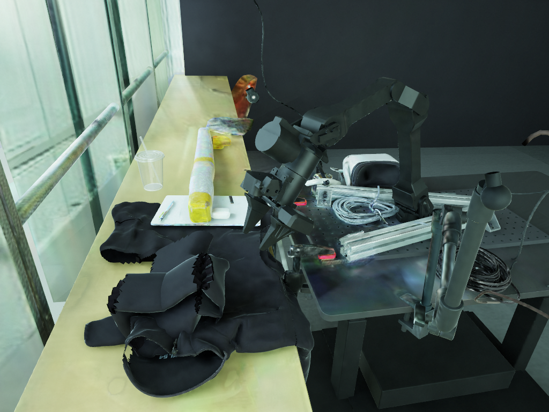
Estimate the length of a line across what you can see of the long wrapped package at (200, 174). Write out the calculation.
Physical size ≈ 8.1 cm
Opposite edges: (190, 174), (214, 176)
Apparent size = √((214 - 190)² + (176 - 174)²) = 24 px
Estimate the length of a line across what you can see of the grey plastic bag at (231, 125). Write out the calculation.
Physical size ≈ 22.8 cm
Opposite edges: (206, 124), (251, 127)
Apparent size = √((251 - 206)² + (127 - 124)²) = 45 px
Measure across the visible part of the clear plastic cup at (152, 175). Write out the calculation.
Physical size ≈ 7.3 cm
Opposite edges: (140, 176), (163, 175)
Apparent size = √((163 - 140)² + (176 - 175)²) = 23 px
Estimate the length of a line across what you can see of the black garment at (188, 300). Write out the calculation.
Physical size ≈ 38.0 cm
Opposite edges: (108, 297), (299, 305)
Apparent size = √((299 - 108)² + (305 - 297)²) = 191 px
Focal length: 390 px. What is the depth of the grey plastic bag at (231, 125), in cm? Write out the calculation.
Depth = focal length × physical size / apparent size = 390 × 22.8 / 45 = 197.6 cm
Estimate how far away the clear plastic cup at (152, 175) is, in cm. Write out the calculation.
Depth = focal length × physical size / apparent size = 390 × 7.3 / 23 = 123.8 cm
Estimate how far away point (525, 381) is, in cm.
135.9
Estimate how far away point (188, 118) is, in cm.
210.9
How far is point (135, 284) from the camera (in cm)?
69.9
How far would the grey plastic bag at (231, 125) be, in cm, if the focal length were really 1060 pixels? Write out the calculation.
Depth = focal length × physical size / apparent size = 1060 × 22.8 / 45 = 537.1 cm
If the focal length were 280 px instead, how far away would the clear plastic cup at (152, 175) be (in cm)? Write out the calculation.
Depth = focal length × physical size / apparent size = 280 × 7.3 / 23 = 88.9 cm
